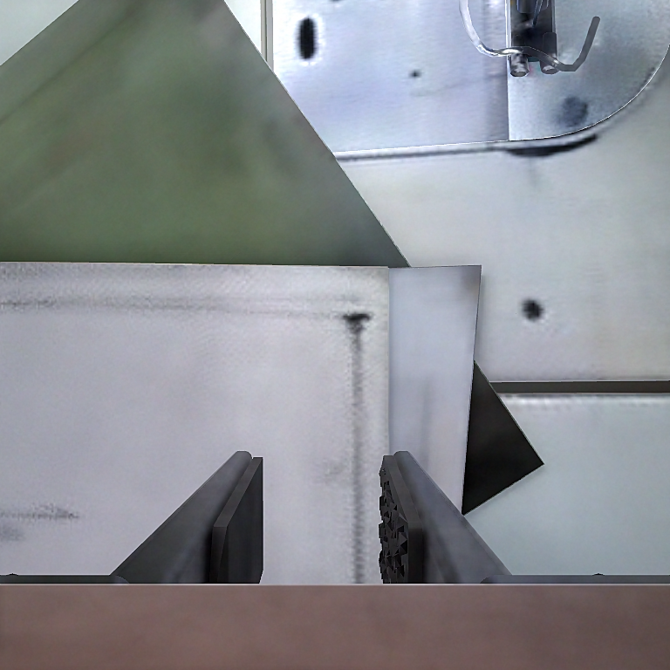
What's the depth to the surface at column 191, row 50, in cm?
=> 18.0 cm
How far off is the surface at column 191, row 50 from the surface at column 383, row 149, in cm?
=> 5.8 cm
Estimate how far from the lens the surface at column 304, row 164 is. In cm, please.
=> 17.4 cm
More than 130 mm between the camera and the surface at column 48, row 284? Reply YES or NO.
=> YES
